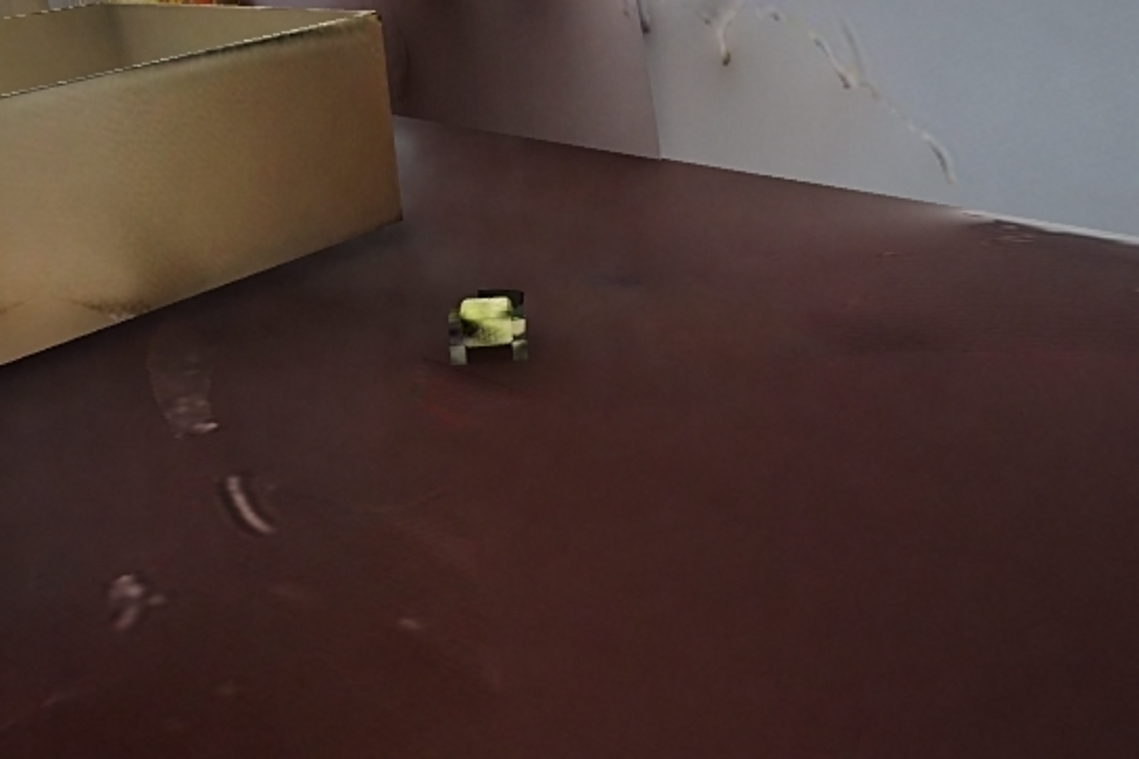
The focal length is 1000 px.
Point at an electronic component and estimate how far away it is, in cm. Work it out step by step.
Position in the image: (478, 315)
Opposite edges: (448, 328), (525, 322)
Size in the image = sqrt((525 - 448)^2 + (328 - 322)^2) = 77 px
Actual size: about 1.5 cm
Depth = focal length * actual size / size in the image = 1000 * 1.5 / 77 = 19.5 cm
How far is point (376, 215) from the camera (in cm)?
27.1
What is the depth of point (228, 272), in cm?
24.6
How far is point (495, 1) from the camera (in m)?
0.352
